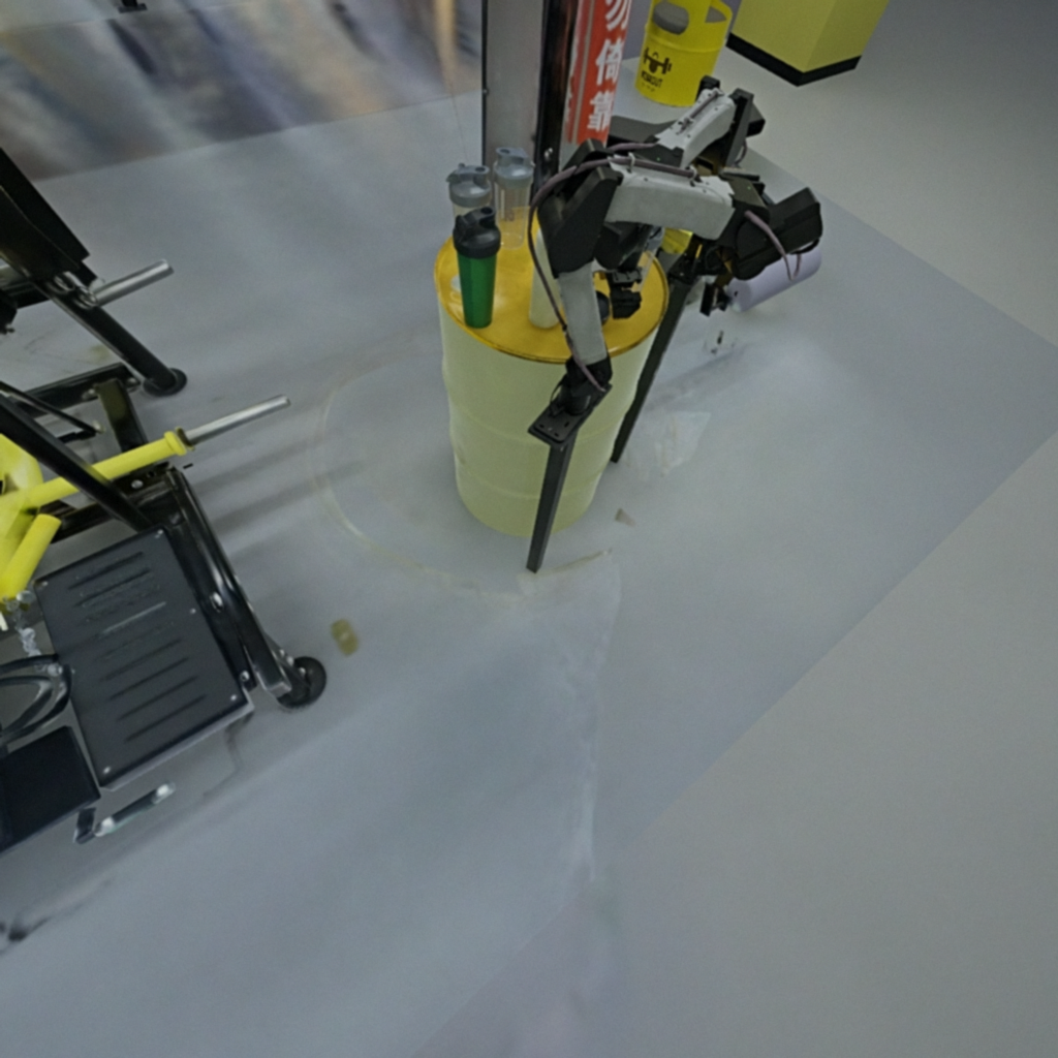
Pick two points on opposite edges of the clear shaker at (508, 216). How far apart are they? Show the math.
Actual size ≈ 14.0 cm
Opposite edges: (505, 248), (511, 189)
Size in pixels = sqrt((511 - 505)^2 + (248 - 189)^2) = 59 px
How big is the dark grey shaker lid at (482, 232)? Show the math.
Actual size ≈ 9.3 cm
Opposite edges: (452, 232), (501, 232)
Size in pixels = 501 - 452 = 49 px
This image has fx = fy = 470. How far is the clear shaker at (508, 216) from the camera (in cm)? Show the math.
Distance from the camera = focal length * actual size / size in pixels = 470 * 14.0 / 59 = 111.5 cm
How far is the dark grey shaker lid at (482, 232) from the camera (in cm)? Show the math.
Distance from the camera = focal length * actual size / size in pixels = 470 * 9.3 / 49 = 89.2 cm
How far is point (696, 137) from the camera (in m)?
0.760
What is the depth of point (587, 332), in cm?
78.2
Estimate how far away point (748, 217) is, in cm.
63.4
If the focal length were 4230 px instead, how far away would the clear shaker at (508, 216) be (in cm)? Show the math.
Distance from the camera = focal length * actual size / size in pixels = 4230 * 14.0 / 59 = 1003.7 cm
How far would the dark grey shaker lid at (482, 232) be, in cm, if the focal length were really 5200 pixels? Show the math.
Distance from the camera = focal length * actual size / size in pixels = 5200 * 9.3 / 49 = 986.9 cm
